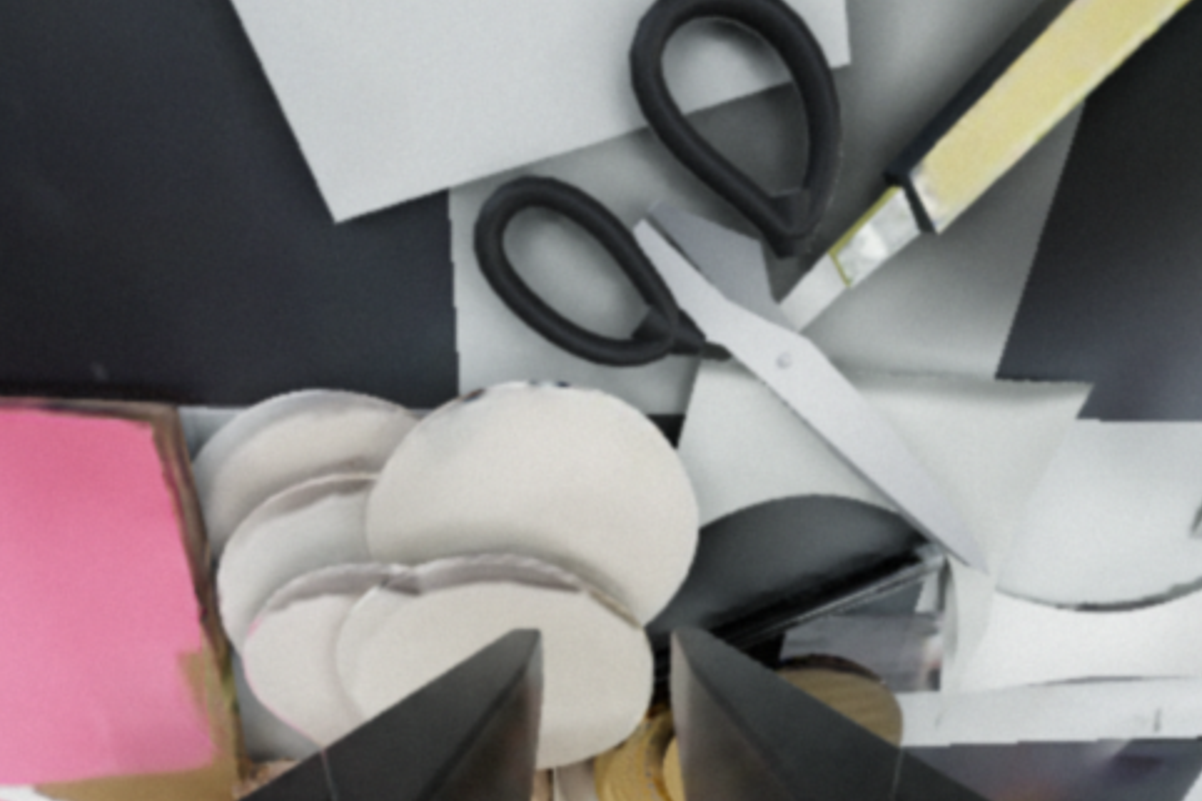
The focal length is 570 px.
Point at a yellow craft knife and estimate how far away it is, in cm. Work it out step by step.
Location: (926, 190)
Opposite edges: (1040, 2), (1107, 74)
Span in pixels = sqrt((1107 - 1040)^2 + (74 - 2)^2) = 98 px
Actual span: about 2.0 cm
Depth = focal length * actual span / span in pixels = 570 * 2.0 / 98 = 11.6 cm
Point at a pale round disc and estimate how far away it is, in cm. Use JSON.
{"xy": [285, 640], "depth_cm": 13.9}
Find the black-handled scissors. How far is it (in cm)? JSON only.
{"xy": [779, 350], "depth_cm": 13.1}
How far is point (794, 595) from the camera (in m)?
0.17
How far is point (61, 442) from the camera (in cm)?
12.8
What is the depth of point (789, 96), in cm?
12.1
